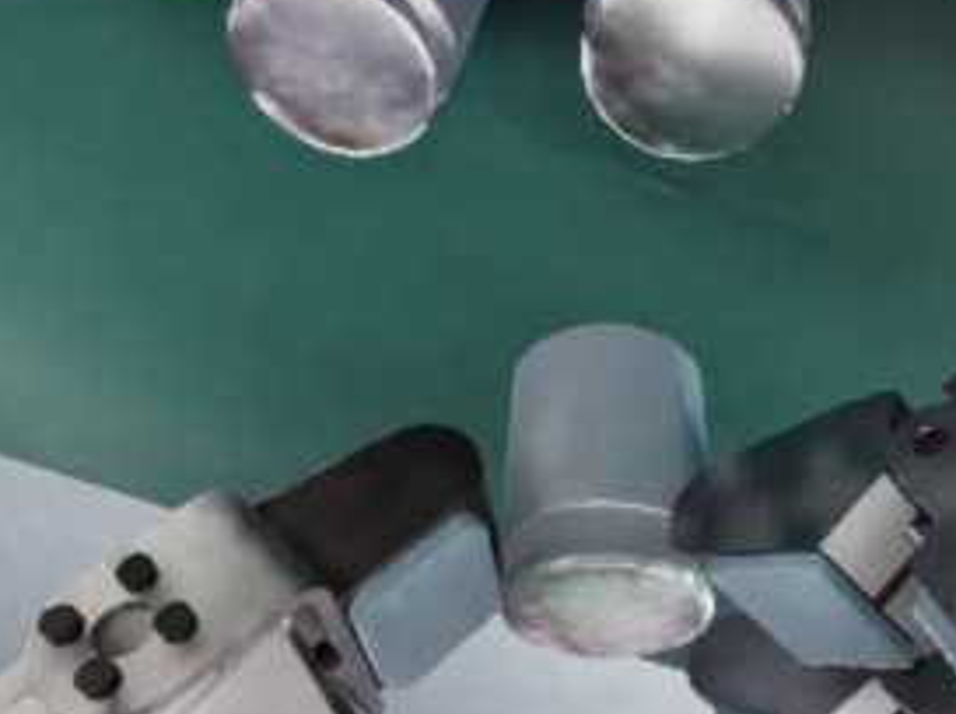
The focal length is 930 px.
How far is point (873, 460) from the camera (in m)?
0.101
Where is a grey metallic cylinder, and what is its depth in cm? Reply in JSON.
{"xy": [618, 582], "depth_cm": 11.7}
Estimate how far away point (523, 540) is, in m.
0.126
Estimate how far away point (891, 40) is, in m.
0.156
